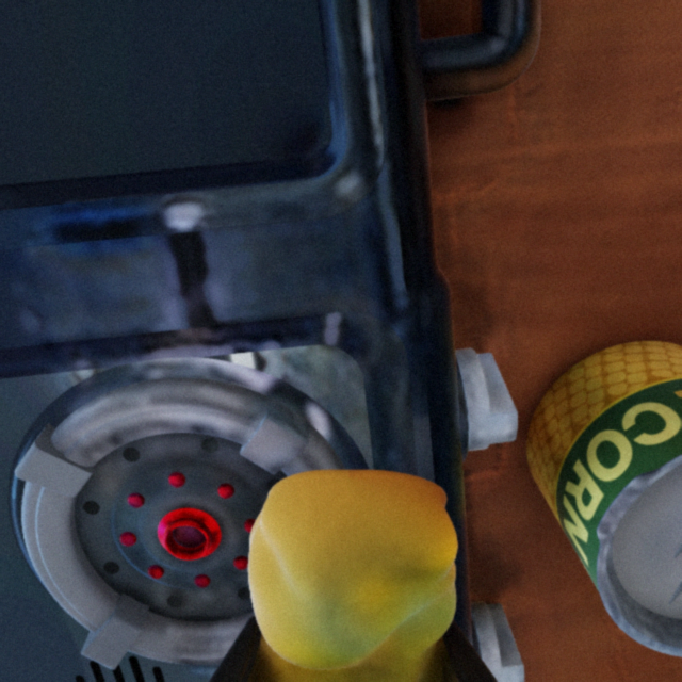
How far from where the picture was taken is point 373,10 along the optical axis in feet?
0.352

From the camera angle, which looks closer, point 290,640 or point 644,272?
point 290,640

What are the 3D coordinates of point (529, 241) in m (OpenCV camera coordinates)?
(0.053, -0.028, 0.169)

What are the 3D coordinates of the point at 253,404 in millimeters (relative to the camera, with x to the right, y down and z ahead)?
(-20, 14, 133)

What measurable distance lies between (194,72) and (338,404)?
85mm

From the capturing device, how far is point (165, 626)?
6.22 inches

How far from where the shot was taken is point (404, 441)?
142 millimetres

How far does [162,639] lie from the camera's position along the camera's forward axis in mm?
156

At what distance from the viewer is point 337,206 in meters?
0.120

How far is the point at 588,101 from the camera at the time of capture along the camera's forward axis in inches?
6.14

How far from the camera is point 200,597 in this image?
0.520ft

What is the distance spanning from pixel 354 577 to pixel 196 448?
0.071m

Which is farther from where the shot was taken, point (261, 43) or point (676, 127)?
point (676, 127)

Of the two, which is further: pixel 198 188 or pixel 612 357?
pixel 612 357

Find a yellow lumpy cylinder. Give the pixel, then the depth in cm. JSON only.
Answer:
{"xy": [310, 574], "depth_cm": 8.1}

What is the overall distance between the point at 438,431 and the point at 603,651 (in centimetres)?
15.3

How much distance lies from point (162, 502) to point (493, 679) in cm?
8.7

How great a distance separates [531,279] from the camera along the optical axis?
17.3 cm
